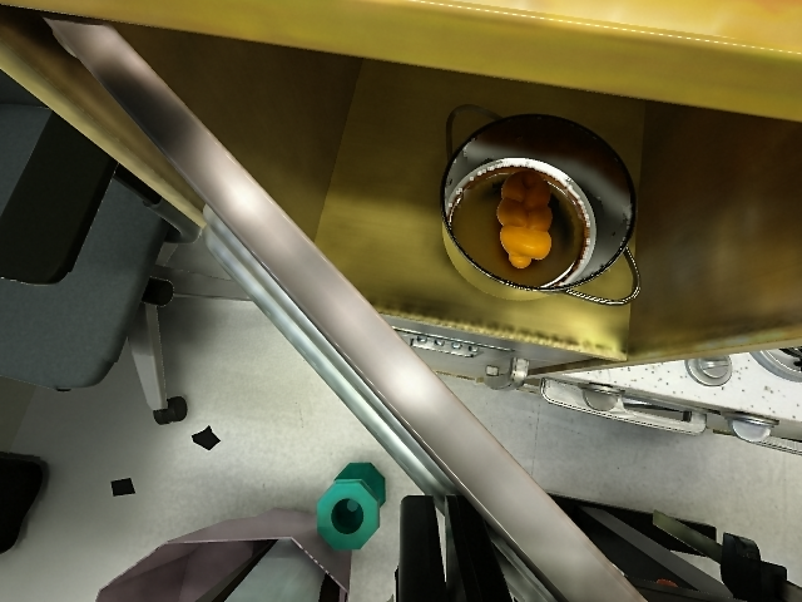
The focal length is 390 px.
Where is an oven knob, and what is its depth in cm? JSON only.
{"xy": [605, 398], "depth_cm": 51.3}
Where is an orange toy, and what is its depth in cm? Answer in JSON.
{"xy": [534, 240], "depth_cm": 29.2}
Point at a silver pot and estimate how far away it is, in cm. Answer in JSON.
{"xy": [550, 152], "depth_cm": 30.4}
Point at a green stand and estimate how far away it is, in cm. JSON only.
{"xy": [347, 521], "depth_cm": 81.7}
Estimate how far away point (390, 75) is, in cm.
35.8
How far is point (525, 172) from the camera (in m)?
0.309
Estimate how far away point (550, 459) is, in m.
0.983
